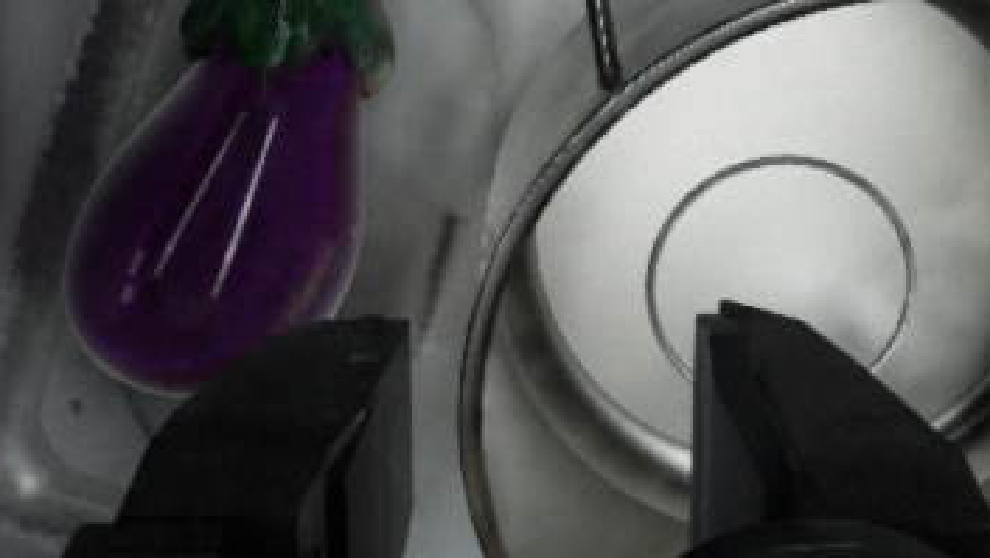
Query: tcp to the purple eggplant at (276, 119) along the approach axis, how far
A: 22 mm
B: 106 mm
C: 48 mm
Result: C: 48 mm
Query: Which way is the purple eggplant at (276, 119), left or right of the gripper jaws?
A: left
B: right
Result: A: left
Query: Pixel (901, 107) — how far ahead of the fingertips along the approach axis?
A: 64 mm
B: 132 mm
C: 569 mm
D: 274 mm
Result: A: 64 mm
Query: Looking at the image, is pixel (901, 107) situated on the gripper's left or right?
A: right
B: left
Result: A: right
